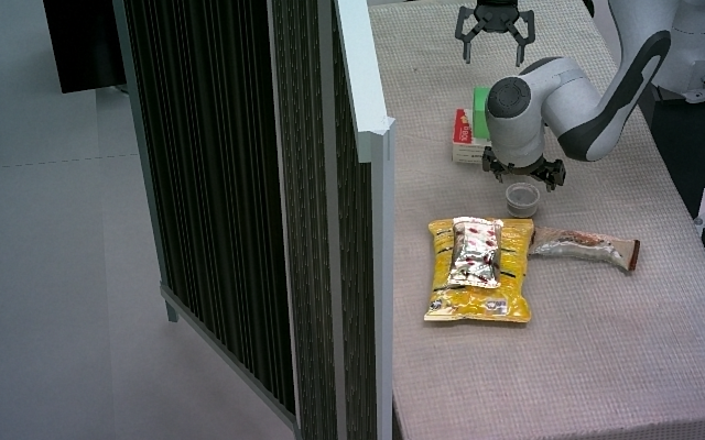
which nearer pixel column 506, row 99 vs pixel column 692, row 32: Pixel column 506, row 99.
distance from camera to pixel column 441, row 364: 2.25 m.
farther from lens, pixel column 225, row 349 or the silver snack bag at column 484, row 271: Pixel column 225, row 349.
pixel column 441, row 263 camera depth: 2.37 m.
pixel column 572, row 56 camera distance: 2.83 m.
